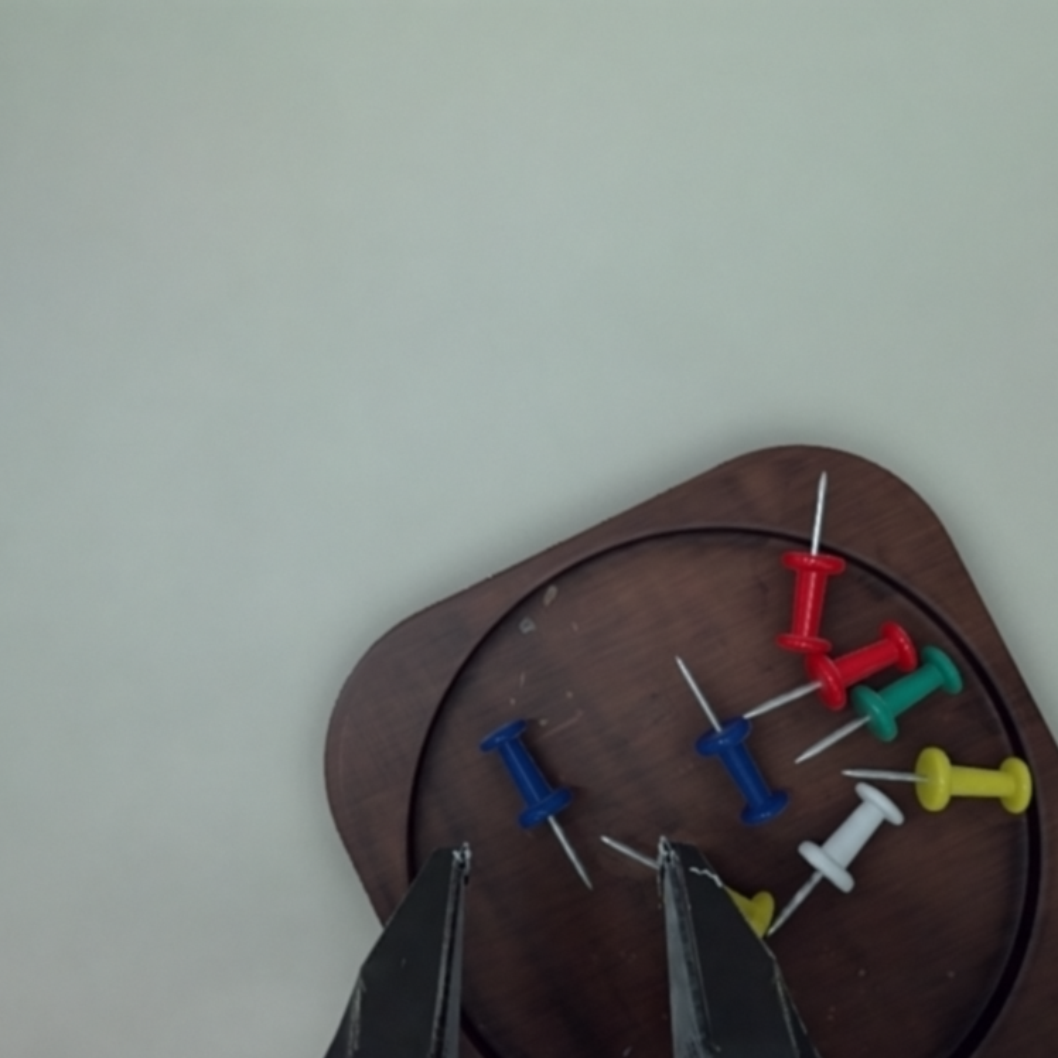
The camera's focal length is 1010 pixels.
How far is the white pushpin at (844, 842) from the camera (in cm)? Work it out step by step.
Physical size ≈ 2.2 cm
Edges: (780, 926), (882, 793)
Apparent size = √((882 − 780)² + (926 − 793)²) = 168 px
Distance from the camera = focal length × physical size / apparent size = 1010 × 2.2 / 168 = 13.2 cm
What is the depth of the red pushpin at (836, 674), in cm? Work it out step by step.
Physical size ≈ 2.2 cm
Edges: (751, 717), (908, 638)
Apparent size = √((908 − 751)² + (717 − 638)²) = 176 px
Distance from the camera = focal length × physical size / apparent size = 1010 × 2.2 / 176 = 12.6 cm
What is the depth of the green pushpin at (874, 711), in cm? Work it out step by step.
Physical size ≈ 2.2 cm
Edges: (803, 752), (954, 666)
Apparent size = √((954 − 803)² + (752 − 666)²) = 174 px
Distance from the camera = focal length × physical size / apparent size = 1010 × 2.2 / 174 = 12.8 cm
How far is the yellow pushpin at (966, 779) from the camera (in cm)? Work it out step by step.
Physical size ≈ 1.9 cm
Edges: (878, 778), (1030, 781)
Apparent size = √((1030 − 878)² + (781 − 778)²) = 152 px
Distance from the camera = focal length × physical size / apparent size = 1010 × 1.9 / 152 = 12.6 cm
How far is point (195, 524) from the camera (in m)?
0.150
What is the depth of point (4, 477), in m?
0.151
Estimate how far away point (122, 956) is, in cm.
14.6
